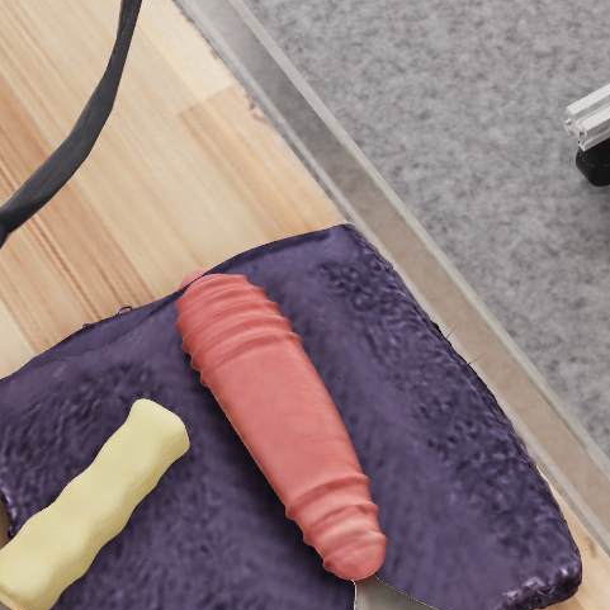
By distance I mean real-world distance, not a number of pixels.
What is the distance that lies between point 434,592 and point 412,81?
860mm

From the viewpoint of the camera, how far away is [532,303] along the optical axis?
3.861 feet

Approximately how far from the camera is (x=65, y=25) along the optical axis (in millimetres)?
525

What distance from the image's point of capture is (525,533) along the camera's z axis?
43.0 cm

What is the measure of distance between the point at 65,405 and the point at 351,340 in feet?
0.21

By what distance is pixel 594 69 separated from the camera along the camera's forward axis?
1.26 metres

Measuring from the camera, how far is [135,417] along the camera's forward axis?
437 millimetres

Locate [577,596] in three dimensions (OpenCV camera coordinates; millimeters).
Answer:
(58, 62, 437)

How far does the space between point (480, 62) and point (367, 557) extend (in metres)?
0.88

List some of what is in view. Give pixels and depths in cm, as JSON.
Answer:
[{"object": "yellow wavy stick", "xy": [17, 575], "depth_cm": 42.0}]

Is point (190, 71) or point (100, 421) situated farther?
point (190, 71)

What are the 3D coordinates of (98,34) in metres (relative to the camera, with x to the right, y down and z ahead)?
(-0.052, -0.068, 0.523)

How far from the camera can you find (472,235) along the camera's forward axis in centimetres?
120.3

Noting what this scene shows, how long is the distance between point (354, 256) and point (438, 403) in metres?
0.04

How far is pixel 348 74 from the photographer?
1.27 meters

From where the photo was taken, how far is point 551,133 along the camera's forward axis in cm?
123.8

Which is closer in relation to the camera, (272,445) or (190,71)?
(272,445)
